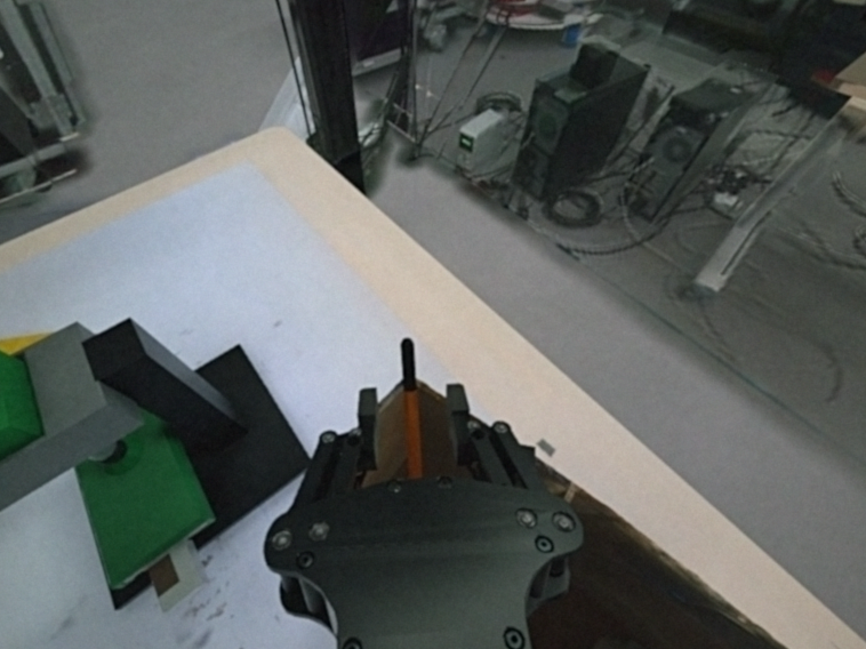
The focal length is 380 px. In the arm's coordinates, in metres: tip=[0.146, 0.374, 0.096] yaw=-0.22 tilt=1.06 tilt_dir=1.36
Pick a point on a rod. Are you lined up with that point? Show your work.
Rod: at (407, 349)
Where the gripper would land if lowered vertically: (413, 427)
Error right in the picture: about -0.001 m
Error up in the picture: about 0.028 m
Picture right, in the arm's axes = (cos(yaw), sin(yaw)) = (cos(-0.22), sin(-0.22)) = (0.976, -0.218)
Picture up, in the arm's axes = (-sin(yaw), cos(yaw)) = (0.218, 0.976)
Move = error right * picture right + error up * picture up = -0.001 * (0.976, -0.218) + 0.028 * (0.218, 0.976) = (0.005, 0.028) m
New position = tip + move = (0.146, 0.374) + (0.005, 0.028) = (0.151, 0.402) m
Distance to move = sqrt(0.005^2 + 0.028^2) = 0.028 m
Lined up (within 0.02 m)? 0.028 >= 0.02, so no
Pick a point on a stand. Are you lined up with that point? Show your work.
Stand: at (105, 366)
Where the gripper would land if lowered vertically: (413, 427)
Error right in the picture: about -0.166 m
Error up in the picture: about 0.042 m
Picture right, in the arm's axes = (cos(yaw), sin(yaw)) = (cos(-0.22), sin(-0.22)) = (0.976, -0.218)
Picture up, in the arm's axes = (-sin(yaw), cos(yaw)) = (0.218, 0.976)
Move = error right * picture right + error up * picture up = -0.166 * (0.976, -0.218) + 0.042 * (0.218, 0.976) = (-0.153, 0.077) m
New position = tip + move = (0.146, 0.374) + (-0.153, 0.077) = (-0.007, 0.451) m
Distance to move = sqrt((-0.153)^2 + 0.077^2) = 0.171 m
Lined up (within 0.02 m)? 0.171 >= 0.02, so no
